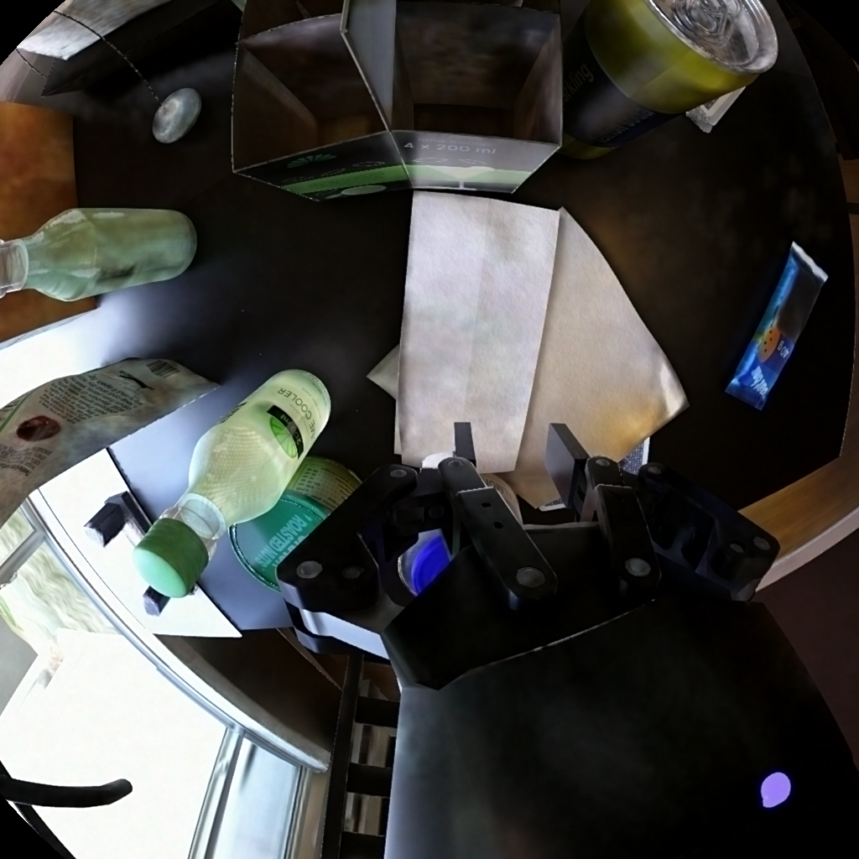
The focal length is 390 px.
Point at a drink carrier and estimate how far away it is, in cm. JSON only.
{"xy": [347, 100], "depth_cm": 14.9}
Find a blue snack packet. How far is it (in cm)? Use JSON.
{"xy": [773, 354], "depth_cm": 20.7}
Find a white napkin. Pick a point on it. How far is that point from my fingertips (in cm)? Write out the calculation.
Where the fingertips would meet: pixel (508, 441), depth: about 17.2 cm
White napkin: pixel (498, 325), depth: about 21.8 cm
Forward = object depth - fingertip depth = 21.8 - 17.2 = 4.6 cm
Right of the fingertips: about 0.5 cm
Down from the fingertips: about -6.6 cm
Total distance = sqrt(forward^2 + right^2 + down^2) = sqrt(4.6^2 + 0.5^2 + (-6.6)^2) = 8.1 cm
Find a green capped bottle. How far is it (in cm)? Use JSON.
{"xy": [254, 448], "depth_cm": 15.6}
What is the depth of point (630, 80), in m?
0.08
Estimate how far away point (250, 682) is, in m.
1.08
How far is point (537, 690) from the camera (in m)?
0.04
